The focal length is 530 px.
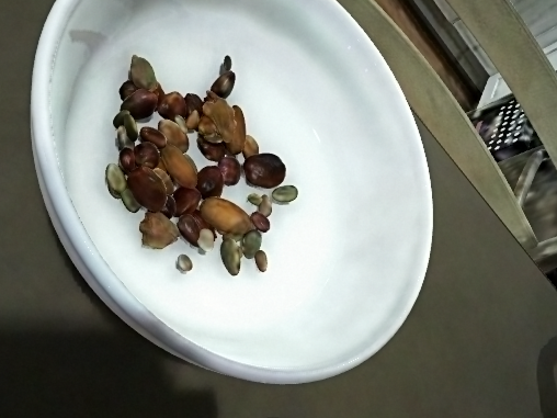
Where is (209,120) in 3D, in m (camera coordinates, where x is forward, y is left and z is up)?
(0.222, 0.028, 0.037)

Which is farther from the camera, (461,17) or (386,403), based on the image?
(461,17)

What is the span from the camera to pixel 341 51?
0.785ft

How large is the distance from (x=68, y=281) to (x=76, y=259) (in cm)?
6.4

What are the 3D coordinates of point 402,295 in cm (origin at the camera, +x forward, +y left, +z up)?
(20.5, -4.9, -3.4)

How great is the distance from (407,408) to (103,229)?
0.633ft

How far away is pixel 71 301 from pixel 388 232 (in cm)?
13.3

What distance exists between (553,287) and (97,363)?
369mm

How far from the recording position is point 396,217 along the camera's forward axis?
0.234 metres

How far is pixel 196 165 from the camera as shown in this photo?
0.735 feet

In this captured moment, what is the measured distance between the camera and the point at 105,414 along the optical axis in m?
0.193

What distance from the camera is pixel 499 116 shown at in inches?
67.82

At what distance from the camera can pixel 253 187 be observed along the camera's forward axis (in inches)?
9.37

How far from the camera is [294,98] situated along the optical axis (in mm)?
253

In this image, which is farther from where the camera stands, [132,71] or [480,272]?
[480,272]

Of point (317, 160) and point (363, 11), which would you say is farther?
point (363, 11)

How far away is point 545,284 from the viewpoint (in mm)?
414
